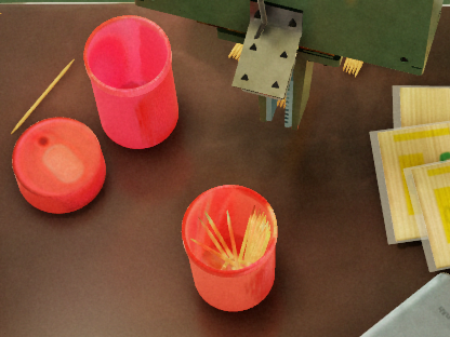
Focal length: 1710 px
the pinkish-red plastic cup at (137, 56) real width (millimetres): 44
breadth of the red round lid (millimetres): 50
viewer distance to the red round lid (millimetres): 962
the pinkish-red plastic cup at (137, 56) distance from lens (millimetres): 988
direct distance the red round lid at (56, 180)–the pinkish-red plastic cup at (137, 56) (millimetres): 86
